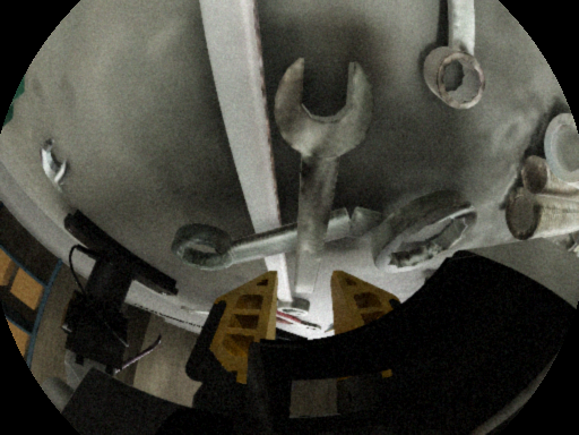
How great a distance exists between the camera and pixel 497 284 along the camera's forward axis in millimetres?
14

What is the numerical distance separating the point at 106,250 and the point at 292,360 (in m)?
0.287

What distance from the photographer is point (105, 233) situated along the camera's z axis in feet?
0.627

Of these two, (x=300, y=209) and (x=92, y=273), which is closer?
(x=300, y=209)

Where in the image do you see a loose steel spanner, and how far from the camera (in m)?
(319,190), 0.077 m

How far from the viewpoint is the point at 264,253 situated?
0.117 m

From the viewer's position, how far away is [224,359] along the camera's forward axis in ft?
0.181

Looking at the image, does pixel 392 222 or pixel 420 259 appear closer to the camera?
pixel 392 222

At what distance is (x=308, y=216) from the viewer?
86 millimetres

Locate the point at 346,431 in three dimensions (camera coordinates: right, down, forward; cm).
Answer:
(1.1, 4.2, 2.4)

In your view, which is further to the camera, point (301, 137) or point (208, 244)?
point (208, 244)

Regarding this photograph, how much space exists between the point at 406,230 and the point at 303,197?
4.5 centimetres

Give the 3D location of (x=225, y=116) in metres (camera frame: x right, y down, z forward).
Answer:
(-0.021, -0.033, 0.059)

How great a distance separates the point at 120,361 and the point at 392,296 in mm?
284

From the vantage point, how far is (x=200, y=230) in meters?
0.100

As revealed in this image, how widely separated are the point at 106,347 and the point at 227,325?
222mm

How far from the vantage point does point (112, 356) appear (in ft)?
0.447

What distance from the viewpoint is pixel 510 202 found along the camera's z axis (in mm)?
72
